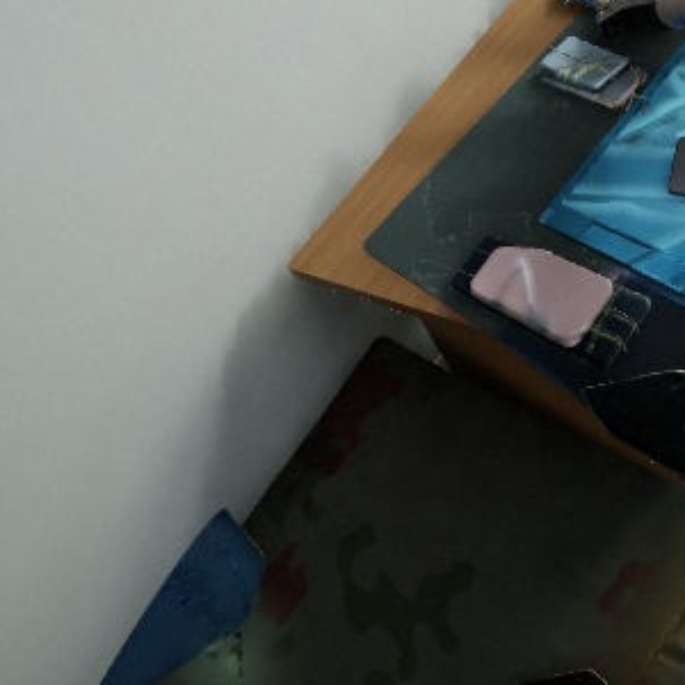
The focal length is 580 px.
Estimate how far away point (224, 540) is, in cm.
88.4
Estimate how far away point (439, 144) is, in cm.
73.6
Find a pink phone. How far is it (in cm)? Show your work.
Location: (574, 300)
Edge pixels: (489, 259), (595, 318)
Size in pixels = √((595 − 489)² + (318 − 259)²) = 121 px
Physical size ≈ 12.3 cm
Distance = focal length × physical size ÷ size in pixels = 580 × 12.3 ÷ 121 = 59.0 cm
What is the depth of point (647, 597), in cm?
74.5
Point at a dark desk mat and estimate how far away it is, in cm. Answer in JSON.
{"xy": [462, 208], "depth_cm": 67.7}
